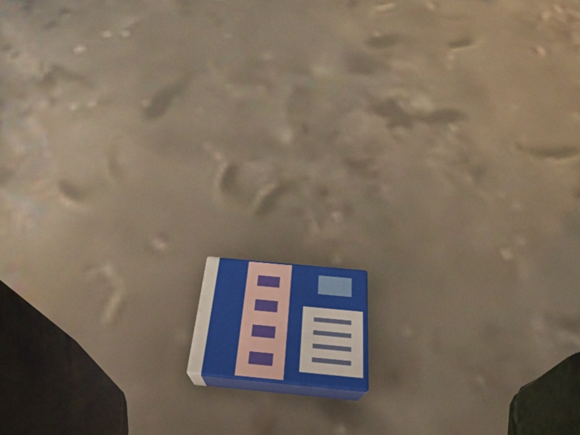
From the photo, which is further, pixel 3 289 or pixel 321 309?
pixel 321 309

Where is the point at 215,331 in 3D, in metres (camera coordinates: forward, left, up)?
(0.151, 0.024, -0.036)

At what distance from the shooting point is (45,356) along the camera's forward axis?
0.060 meters

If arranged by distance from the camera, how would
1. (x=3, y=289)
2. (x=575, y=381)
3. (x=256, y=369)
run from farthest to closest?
1. (x=256, y=369)
2. (x=575, y=381)
3. (x=3, y=289)

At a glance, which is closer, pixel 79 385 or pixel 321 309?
pixel 79 385

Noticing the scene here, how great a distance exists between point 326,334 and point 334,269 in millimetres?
23

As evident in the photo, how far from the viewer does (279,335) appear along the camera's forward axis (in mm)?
151

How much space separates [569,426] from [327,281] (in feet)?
0.300

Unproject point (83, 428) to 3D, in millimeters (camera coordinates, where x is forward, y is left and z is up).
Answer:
(72, 32, -32)

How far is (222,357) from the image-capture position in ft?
0.481

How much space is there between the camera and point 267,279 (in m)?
0.161

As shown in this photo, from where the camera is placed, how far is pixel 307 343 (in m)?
0.150

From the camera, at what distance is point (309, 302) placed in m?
0.157

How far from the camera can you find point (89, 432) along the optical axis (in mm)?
74

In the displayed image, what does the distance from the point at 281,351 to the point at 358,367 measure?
0.079 feet

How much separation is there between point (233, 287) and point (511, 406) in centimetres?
9.0

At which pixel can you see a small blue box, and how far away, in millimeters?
[290,331], 152 millimeters

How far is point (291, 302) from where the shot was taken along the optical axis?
0.514 ft
